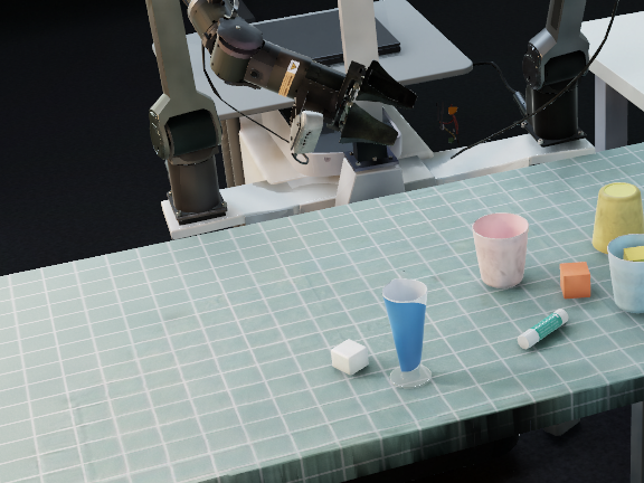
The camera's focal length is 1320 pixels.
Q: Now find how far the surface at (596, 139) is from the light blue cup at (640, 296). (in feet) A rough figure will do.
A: 4
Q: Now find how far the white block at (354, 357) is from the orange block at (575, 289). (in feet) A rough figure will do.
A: 1
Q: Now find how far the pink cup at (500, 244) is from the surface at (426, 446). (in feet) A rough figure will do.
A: 1
